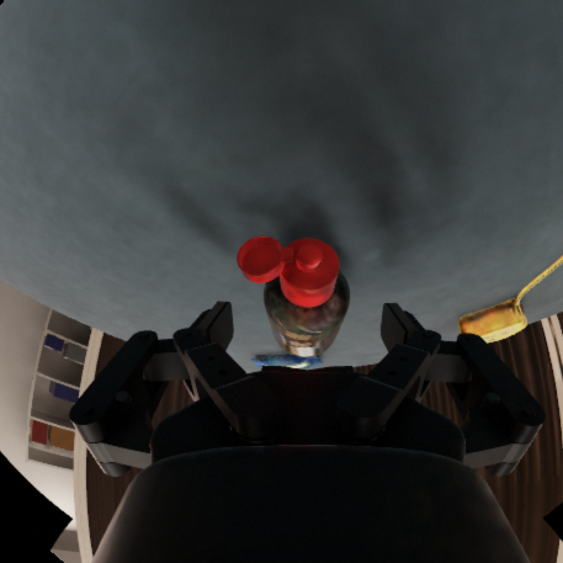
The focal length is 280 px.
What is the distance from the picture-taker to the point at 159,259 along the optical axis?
18.5 centimetres

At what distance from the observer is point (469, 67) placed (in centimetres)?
5.6

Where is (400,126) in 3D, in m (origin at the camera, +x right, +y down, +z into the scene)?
(0.044, -0.058, 0.085)

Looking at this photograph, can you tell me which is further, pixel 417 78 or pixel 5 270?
pixel 5 270

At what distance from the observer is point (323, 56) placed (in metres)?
0.065

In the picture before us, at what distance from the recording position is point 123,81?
0.239ft

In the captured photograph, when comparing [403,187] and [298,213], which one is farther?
[298,213]

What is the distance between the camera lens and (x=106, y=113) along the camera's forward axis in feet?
0.277

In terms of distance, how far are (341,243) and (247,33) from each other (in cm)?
11.9

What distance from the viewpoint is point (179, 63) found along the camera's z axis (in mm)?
69

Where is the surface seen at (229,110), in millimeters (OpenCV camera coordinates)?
(-21, -61, 86)

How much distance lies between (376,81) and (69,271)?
293 millimetres

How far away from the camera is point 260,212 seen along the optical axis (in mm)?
136

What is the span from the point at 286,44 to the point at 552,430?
0.918 m

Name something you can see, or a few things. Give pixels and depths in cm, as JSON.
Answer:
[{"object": "dark bottle", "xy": [313, 301], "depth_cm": 13.3}, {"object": "yellow case", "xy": [503, 324], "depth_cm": 22.0}]

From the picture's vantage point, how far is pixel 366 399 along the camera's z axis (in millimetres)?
61

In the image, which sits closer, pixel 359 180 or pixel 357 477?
pixel 357 477

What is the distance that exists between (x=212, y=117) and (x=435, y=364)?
0.131 meters
